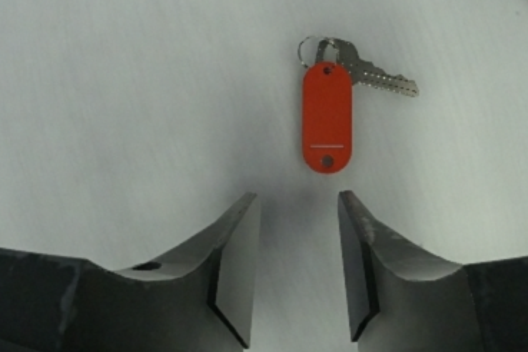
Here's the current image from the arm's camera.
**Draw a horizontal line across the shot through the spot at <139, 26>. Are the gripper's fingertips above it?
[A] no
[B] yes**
A

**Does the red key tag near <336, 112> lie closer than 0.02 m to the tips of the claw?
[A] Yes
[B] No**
B

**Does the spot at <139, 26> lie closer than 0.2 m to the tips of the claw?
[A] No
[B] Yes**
B

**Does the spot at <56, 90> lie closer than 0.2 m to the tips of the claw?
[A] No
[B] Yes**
B

